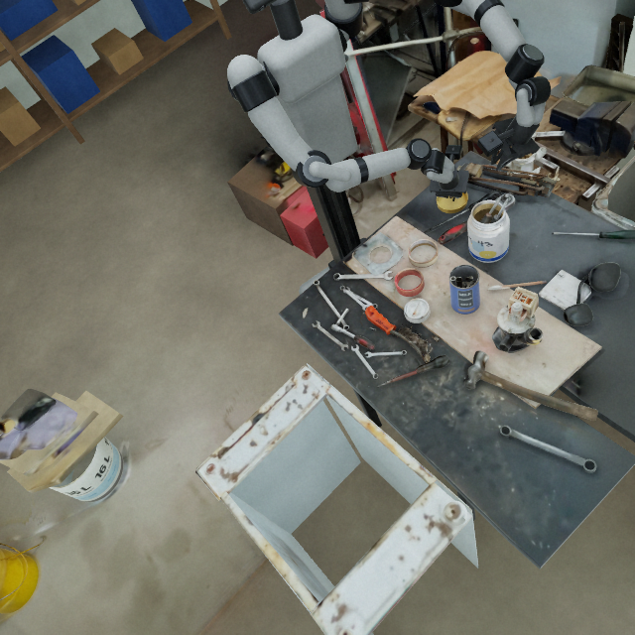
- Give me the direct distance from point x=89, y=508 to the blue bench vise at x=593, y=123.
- 2.33 m.
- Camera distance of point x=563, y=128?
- 1.77 m.
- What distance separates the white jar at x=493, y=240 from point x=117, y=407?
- 1.89 m.
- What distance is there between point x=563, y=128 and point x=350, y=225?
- 0.77 m.
